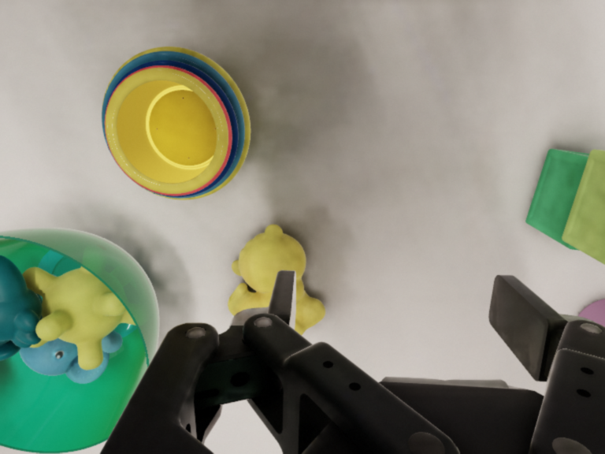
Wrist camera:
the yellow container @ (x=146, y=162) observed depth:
231 millimeters
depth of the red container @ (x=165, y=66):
203 millimeters
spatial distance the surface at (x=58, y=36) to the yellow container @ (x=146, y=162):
112 millimeters
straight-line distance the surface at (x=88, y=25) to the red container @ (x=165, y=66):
97 millimeters
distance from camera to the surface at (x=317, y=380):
84 millimeters
